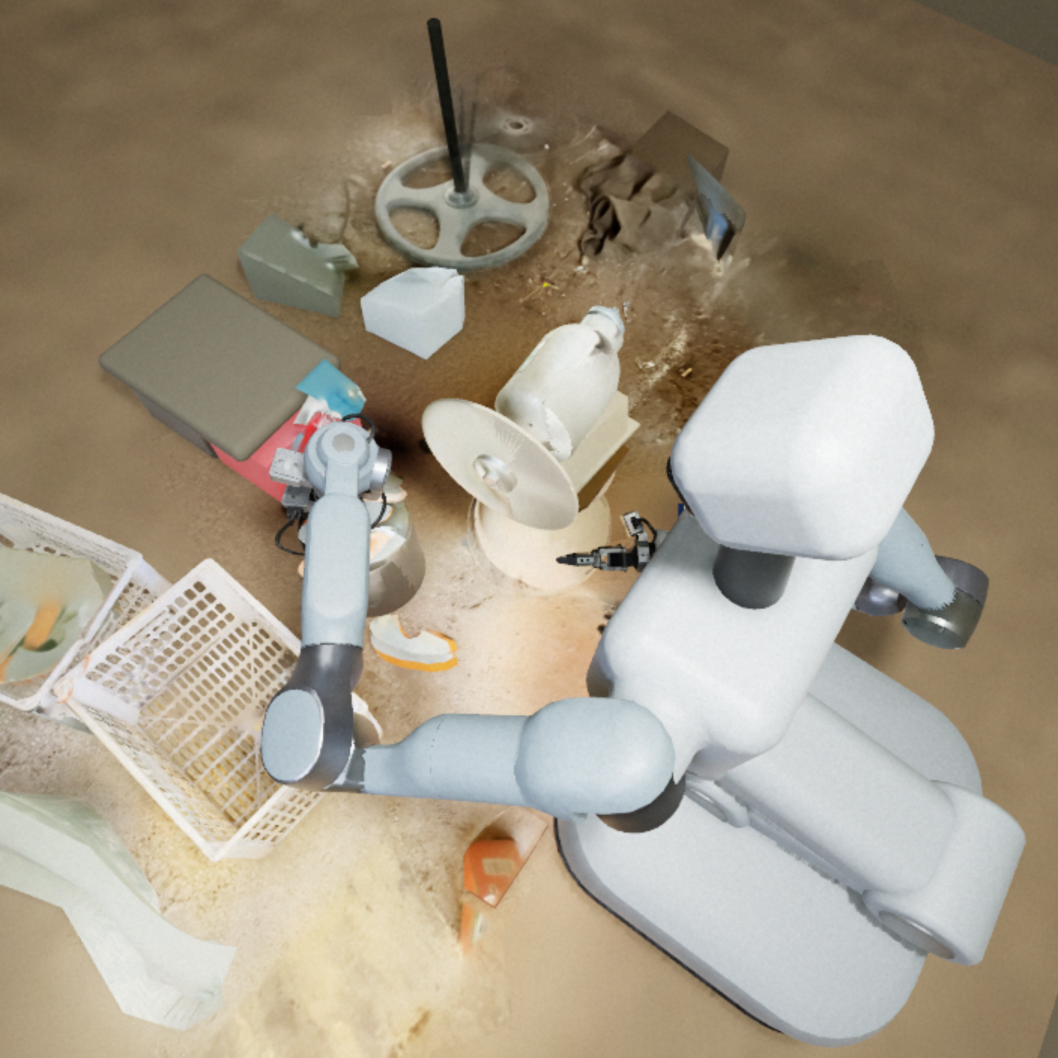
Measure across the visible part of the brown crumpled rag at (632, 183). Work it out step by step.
Actual span ≈ 27.8 cm
Endpoints: (603, 162), (686, 223)
Apparent span = √((686 − 603)² + (223 − 162)²) = 103 px
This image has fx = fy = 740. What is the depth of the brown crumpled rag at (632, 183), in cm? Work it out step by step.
Distance = focal length × actual span ÷ apparent span = 740 × 27.8 ÷ 103 = 199.7 cm
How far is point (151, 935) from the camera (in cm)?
104.6
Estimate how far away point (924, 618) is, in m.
1.006
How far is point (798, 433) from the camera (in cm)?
46.6
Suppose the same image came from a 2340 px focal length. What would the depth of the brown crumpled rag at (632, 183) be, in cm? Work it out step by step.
Distance = focal length × actual span ÷ apparent span = 2340 × 27.8 ÷ 103 = 631.6 cm
